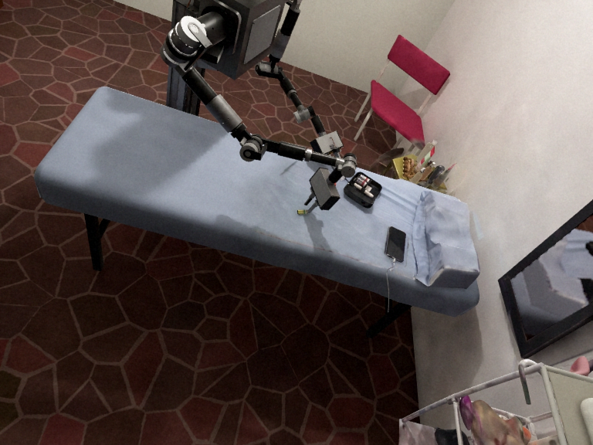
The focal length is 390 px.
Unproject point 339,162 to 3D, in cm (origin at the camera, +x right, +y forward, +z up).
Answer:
(15.5, 142.9, 21.7)

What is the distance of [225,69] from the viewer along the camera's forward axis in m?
1.519

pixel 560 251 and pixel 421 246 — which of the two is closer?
pixel 560 251

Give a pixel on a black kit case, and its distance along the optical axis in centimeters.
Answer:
(357,197), 178.4 centimeters

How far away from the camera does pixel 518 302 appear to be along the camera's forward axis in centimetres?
160.5

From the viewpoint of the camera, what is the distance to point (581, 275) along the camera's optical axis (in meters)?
1.341

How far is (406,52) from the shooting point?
115.72 inches

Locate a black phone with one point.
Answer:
[394, 242]

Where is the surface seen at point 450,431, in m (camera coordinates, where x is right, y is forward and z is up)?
(0.627, 1.605, -0.850)

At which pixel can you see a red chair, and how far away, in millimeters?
(405, 56), 2956 millimeters

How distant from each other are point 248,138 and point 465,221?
106.8 centimetres

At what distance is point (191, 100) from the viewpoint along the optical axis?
6.202 ft

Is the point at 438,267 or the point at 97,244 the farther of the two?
the point at 97,244

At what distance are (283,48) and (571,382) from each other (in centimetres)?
172.0

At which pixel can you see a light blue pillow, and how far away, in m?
(435, 259), 1.675 m

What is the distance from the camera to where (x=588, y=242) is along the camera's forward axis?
1347 mm

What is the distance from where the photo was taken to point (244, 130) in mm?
1368

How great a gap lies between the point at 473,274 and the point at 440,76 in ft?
5.869

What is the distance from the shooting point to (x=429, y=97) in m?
2.991

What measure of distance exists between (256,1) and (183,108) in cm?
67.3

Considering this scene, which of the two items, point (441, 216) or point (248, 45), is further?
point (441, 216)
